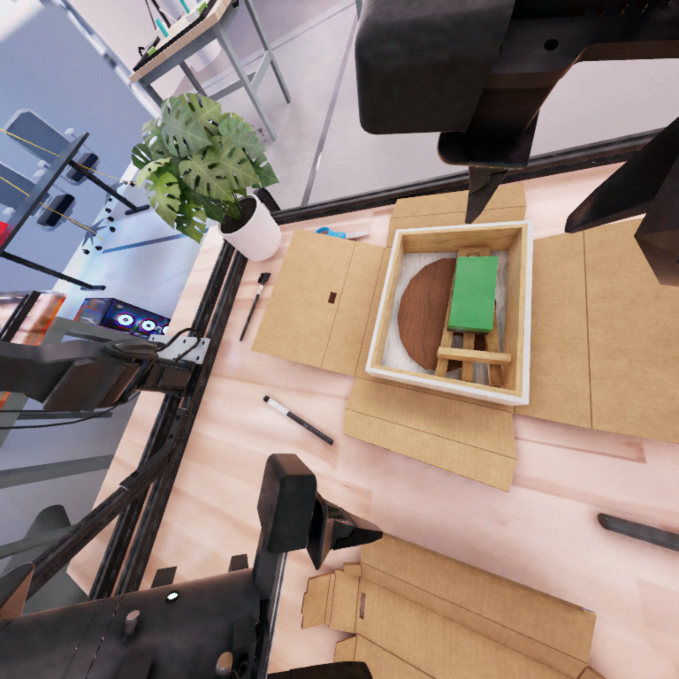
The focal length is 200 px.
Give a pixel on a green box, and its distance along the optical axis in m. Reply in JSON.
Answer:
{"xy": [474, 275], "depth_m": 0.243}

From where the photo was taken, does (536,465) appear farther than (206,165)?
No

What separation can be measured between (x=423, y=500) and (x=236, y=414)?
29.5 centimetres

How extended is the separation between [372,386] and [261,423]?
0.187 m

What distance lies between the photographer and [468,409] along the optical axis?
0.229m

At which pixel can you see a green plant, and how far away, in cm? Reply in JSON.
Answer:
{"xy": [242, 232], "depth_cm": 35.2}

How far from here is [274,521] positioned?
0.111 meters

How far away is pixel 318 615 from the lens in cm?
20.6

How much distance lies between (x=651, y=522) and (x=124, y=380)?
1.850ft

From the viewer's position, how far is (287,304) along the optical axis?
1.038 ft

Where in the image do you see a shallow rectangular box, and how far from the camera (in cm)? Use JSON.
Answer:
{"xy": [512, 255], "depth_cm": 25.1}

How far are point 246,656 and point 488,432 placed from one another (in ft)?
0.773

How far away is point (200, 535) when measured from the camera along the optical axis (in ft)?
0.971

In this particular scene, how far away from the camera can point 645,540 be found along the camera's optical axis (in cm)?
16.0

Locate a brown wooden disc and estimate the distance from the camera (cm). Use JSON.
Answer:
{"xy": [428, 324], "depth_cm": 26.9}

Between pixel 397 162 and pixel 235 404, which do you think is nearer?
pixel 235 404

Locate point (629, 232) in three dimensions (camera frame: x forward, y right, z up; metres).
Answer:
(0.209, 0.299, 0.110)

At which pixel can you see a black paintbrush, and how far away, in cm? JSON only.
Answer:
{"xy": [670, 541], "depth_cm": 15.5}

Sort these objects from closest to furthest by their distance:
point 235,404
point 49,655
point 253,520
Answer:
point 49,655, point 253,520, point 235,404

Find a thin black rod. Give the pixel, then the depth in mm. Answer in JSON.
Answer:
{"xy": [280, 408], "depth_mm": 306}

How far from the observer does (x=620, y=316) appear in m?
0.194

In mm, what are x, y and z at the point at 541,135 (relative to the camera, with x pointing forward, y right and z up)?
(1222, 1214, 1225)

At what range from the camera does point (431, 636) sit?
0.616 ft
